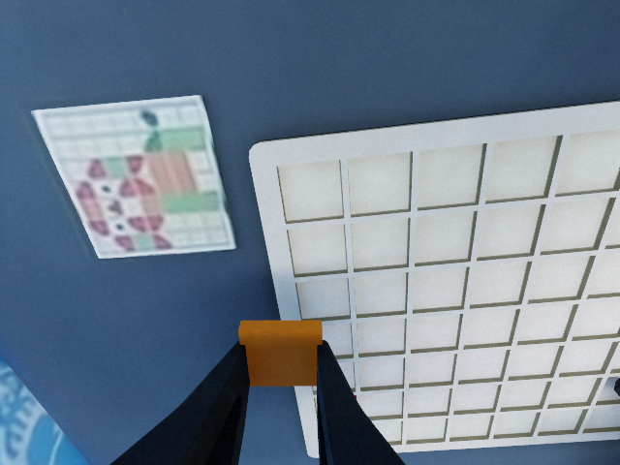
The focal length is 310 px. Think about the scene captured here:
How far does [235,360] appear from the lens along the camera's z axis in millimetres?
85

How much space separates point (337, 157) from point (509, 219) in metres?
0.083

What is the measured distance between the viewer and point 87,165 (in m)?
0.129

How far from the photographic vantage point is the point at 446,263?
14.7 centimetres

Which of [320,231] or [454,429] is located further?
[454,429]

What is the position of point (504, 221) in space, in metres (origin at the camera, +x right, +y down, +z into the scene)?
(0.087, -0.005, 0.139)

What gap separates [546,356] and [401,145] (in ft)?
0.507

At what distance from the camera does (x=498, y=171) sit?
129 millimetres

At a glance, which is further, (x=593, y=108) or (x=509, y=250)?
(x=509, y=250)

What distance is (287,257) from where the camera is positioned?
145mm

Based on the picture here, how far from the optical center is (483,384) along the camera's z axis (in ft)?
0.604

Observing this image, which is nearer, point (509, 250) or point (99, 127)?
point (99, 127)

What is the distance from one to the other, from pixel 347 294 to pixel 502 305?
7.9 centimetres

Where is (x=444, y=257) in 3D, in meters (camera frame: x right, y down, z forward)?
(0.064, 0.012, 0.148)

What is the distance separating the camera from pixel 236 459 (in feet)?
0.281

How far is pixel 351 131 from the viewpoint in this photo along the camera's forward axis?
122mm

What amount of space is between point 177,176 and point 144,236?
0.035 metres
